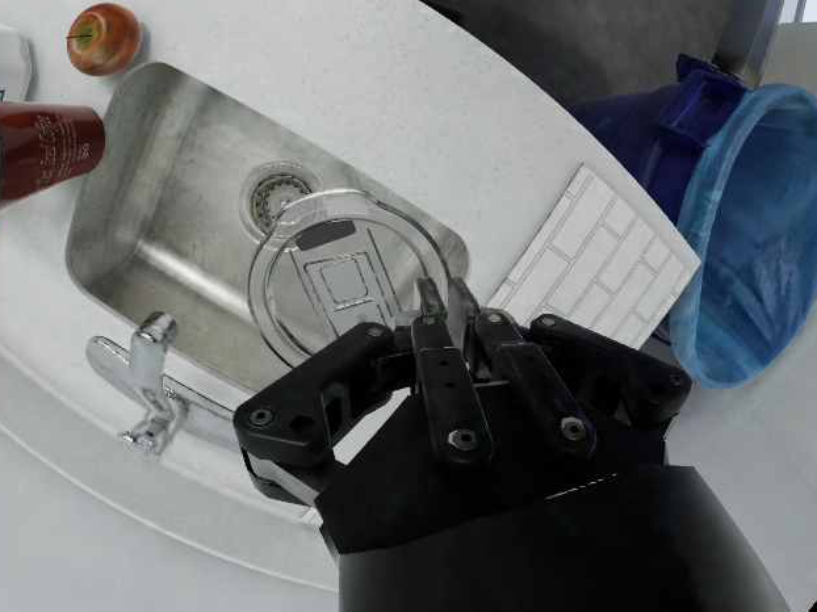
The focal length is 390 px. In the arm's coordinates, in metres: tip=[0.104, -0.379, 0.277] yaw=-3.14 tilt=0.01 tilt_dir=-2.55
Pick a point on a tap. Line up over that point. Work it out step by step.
Tap: at (147, 352)
Spot straight below the gripper: (389, 183)
Offset right in the picture ≈ -0.164 m
Offset up in the picture ≈ -0.047 m
Picture right, in the arm's axes = (cos(yaw), sin(yaw)) = (cos(-3.14), sin(-3.14)) = (-1.000, -0.002)
Picture up, in the arm's axes = (-sin(yaw), cos(yaw)) = (0.002, -1.000)
Move = offset right × picture right + offset up × picture up = -0.164 × (-1.000, -0.002) + (-0.047) × (0.002, -1.000) = (0.164, 0.047) m
New position = tip + move = (0.104, -0.379) + (0.164, 0.047) = (0.268, -0.332) m
Distance to move = √(0.164² + 0.047²) = 0.171 m
Lined up already (within 0.02 m)? 0.171 ≥ 0.02, so no
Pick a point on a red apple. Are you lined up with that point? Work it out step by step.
Red apple: at (100, 28)
Spot straight below the gripper: (389, 183)
Offset right in the picture ≈ -0.236 m
Offset up in the picture ≈ 0.172 m
Picture right, in the arm's axes = (cos(yaw), sin(yaw)) = (cos(-3.14), sin(-3.14)) = (-1.000, -0.002)
Picture up, in the arm's axes = (-sin(yaw), cos(yaw)) = (0.002, -1.000)
Move = offset right × picture right + offset up × picture up = -0.236 × (-1.000, -0.002) + 0.172 × (0.002, -1.000) = (0.236, -0.172) m
New position = tip + move = (0.104, -0.379) + (0.236, -0.172) = (0.340, -0.551) m
Distance to move = √(0.236² + (-0.172)²) = 0.292 m
Lined up (within 0.02 m)? 0.292 ≥ 0.02, so no
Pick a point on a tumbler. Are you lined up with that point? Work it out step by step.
Tumbler: at (5, 135)
Spot straight below the gripper: (389, 183)
Offset right in the picture ≈ -0.266 m
Offset up in the picture ≈ 0.096 m
Picture right, in the arm's axes = (cos(yaw), sin(yaw)) = (cos(-3.14), sin(-3.14)) = (-1.000, -0.002)
Picture up, in the arm's axes = (-sin(yaw), cos(yaw)) = (0.002, -1.000)
Move = offset right × picture right + offset up × picture up = -0.266 × (-1.000, -0.002) + 0.096 × (0.002, -1.000) = (0.266, -0.095) m
New position = tip + move = (0.104, -0.379) + (0.266, -0.095) = (0.370, -0.474) m
Distance to move = √(0.266² + (-0.095)²) = 0.282 m
Lined up (within 0.02 m)? 0.282 ≥ 0.02, so no
